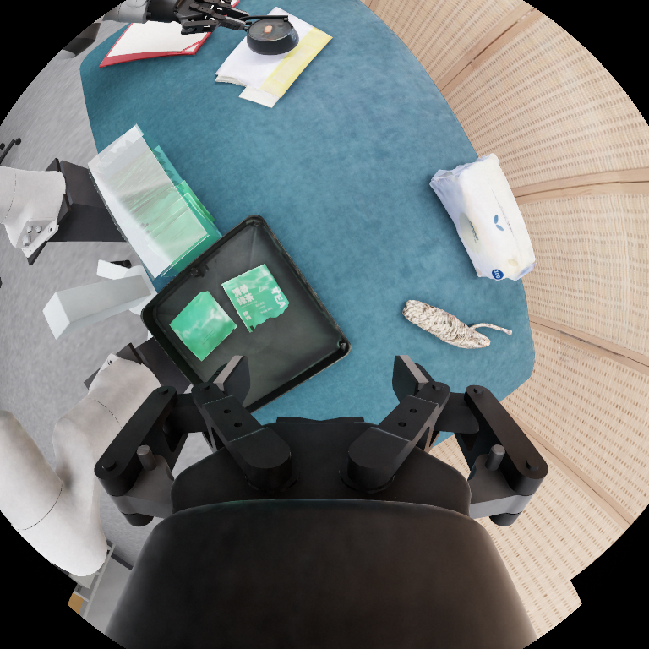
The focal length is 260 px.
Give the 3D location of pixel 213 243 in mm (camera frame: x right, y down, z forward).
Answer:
(-171, -124, 366)

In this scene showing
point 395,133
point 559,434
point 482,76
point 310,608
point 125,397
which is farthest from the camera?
point 559,434

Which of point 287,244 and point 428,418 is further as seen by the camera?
point 287,244

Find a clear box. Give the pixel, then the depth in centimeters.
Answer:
(159, 246), 29.6 centimeters

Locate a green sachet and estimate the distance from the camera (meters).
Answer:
[259, 292], 0.415 meters

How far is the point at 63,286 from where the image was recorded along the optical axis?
3.205 ft

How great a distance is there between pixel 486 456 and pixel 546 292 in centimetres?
105.2

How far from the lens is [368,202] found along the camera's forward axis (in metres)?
0.408

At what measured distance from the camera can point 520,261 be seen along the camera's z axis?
14.04 inches

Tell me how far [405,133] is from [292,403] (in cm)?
55.8

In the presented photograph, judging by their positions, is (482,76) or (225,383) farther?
(482,76)

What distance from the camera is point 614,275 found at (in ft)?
1.342

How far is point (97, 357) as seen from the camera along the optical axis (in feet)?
3.638

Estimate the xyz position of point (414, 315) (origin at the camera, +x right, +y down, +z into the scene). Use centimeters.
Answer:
(15.5, -1.5, 43.3)

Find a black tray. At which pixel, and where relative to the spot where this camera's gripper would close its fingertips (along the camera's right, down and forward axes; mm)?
(290,345), offset (-58, 10, 298)

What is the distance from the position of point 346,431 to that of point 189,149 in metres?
0.499

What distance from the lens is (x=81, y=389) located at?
1.141 m

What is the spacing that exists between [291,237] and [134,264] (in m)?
1.077

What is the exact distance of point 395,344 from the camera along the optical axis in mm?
479

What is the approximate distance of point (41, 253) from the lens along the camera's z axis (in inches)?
35.26

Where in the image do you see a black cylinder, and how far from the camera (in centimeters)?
[283, 37], 23.8 centimeters
